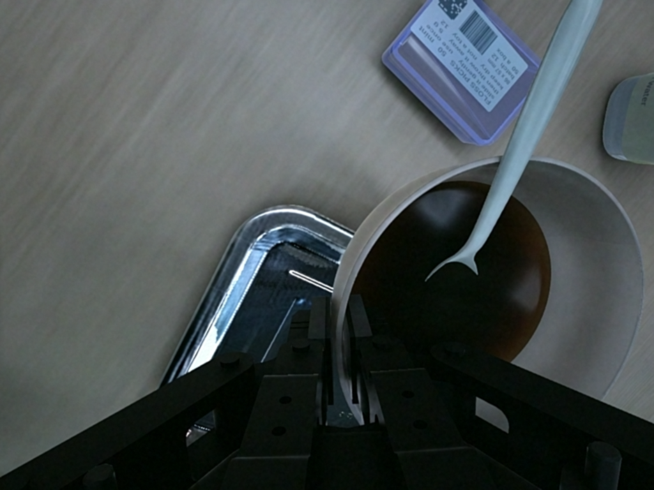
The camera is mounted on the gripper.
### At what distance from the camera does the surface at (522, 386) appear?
around 91 millimetres

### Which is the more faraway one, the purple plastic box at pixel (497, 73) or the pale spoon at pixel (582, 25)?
the purple plastic box

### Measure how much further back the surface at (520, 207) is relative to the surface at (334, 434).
around 95 millimetres

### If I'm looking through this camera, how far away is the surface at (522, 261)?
around 183 millimetres

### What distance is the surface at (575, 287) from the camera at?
around 179 millimetres

